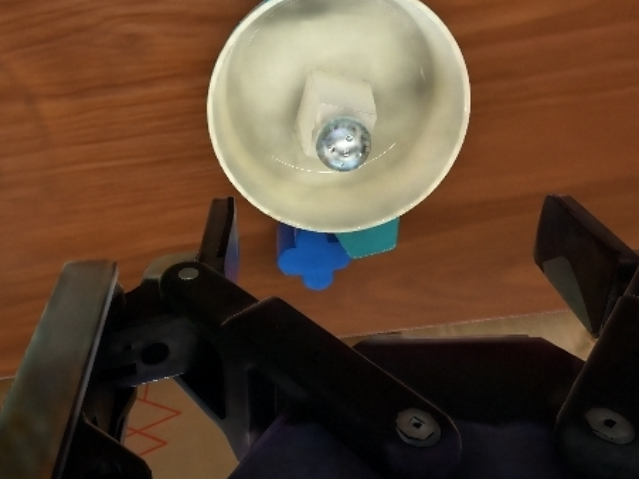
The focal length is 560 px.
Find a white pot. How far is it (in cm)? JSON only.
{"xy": [404, 50], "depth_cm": 30.8}
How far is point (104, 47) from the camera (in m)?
0.311
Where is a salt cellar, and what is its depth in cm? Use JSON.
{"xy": [337, 101], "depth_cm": 26.8}
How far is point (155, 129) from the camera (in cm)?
33.0
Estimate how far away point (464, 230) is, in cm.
35.8
